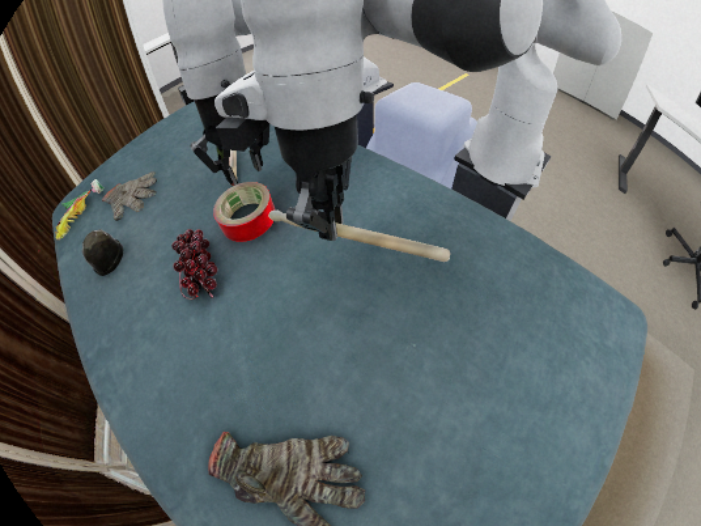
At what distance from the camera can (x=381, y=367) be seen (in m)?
0.358

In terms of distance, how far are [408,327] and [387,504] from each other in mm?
231

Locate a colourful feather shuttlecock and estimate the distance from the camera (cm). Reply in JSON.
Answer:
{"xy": [73, 208], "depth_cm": 55.9}

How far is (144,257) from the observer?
47.7cm

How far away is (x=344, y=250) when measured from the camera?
458 millimetres

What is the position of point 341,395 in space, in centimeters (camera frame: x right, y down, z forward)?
(-1.2, 16.3, 34.1)

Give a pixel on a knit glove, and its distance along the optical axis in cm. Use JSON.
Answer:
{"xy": [271, 482], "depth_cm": 26.3}

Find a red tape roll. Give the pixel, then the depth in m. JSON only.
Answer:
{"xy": [249, 190], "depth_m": 0.499}

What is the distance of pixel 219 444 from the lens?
29.7cm

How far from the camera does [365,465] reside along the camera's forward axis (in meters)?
0.292

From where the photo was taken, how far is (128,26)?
668 millimetres

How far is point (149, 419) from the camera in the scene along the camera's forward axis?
320 mm

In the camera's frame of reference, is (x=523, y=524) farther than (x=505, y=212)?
No

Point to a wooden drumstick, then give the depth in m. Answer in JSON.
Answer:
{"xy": [438, 253], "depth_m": 0.338}

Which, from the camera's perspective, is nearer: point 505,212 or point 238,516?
point 238,516

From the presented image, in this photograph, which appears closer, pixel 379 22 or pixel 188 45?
pixel 379 22

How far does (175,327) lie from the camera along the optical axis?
398mm

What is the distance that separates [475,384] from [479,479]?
4.97 inches

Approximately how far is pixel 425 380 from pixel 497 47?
13.77 inches

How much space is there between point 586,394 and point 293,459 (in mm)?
399

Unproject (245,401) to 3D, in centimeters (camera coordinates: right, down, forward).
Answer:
(-13.8, 17.8, 34.0)
